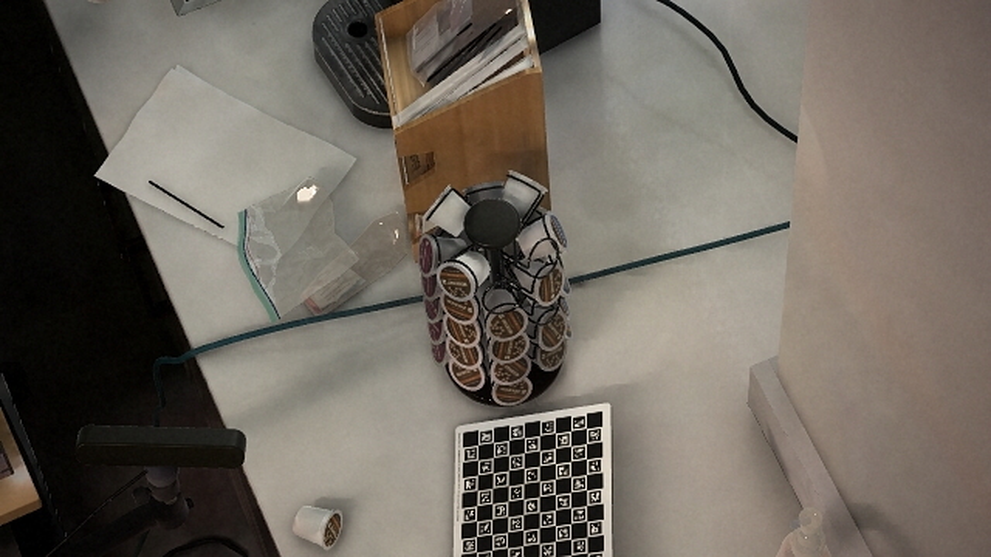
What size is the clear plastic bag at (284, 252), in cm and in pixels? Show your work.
Actual size ≈ 12.5 cm
Endpoints: (244, 273), (334, 227)
Size in pixels = √((334 − 244)² + (273 − 227)²) = 101 px
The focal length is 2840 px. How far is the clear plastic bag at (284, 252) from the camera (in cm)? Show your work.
Depth = focal length × actual size / size in pixels = 2840 × 12.5 / 101 = 351.5 cm
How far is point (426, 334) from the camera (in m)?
3.517
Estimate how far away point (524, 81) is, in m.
3.225
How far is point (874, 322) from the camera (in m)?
2.858
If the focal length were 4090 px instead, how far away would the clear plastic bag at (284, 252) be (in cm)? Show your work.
Depth = focal length × actual size / size in pixels = 4090 × 12.5 / 101 = 506.2 cm
